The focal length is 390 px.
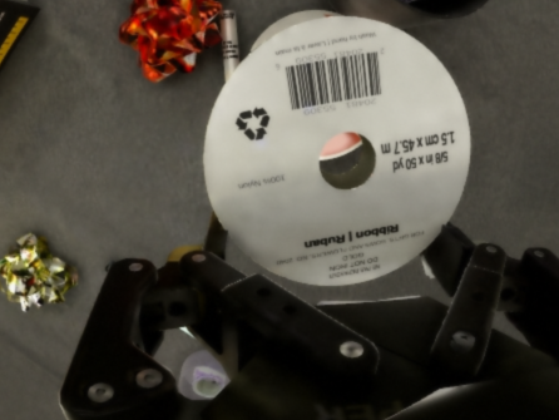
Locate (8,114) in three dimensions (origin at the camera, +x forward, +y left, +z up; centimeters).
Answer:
(25.1, 21.6, 7.3)

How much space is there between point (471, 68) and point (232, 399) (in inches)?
11.67

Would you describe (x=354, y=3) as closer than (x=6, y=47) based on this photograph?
Yes

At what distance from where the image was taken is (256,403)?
0.226ft

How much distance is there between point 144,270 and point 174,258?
1.8 centimetres

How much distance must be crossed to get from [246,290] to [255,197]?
47 mm

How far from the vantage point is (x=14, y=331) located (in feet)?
1.05

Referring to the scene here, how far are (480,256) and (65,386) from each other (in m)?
0.12

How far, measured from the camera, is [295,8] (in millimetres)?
247

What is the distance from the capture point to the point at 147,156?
27.3 centimetres

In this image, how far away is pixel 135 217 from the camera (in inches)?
11.34

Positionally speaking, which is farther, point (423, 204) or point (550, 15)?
point (550, 15)

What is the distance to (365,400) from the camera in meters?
0.07

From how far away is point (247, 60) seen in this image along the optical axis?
0.12 m

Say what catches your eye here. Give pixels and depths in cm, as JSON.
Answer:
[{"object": "white disc", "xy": [302, 245], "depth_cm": 14.3}, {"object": "red bow", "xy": [184, 5], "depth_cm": 21.5}, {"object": "gold bow", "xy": [28, 282], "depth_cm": 27.2}]

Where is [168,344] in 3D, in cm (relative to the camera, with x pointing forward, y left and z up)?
(33.1, 9.8, -12.3)

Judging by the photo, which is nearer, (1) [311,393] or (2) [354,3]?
(1) [311,393]

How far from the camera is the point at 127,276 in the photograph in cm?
10.2
